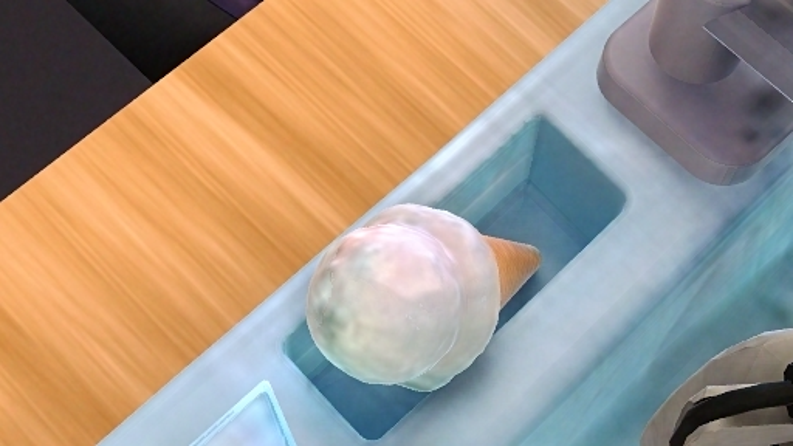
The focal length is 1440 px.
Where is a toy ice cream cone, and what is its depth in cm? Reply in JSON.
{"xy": [381, 298], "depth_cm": 31.3}
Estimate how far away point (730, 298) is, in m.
0.406
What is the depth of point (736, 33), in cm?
33.9
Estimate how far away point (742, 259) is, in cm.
39.3
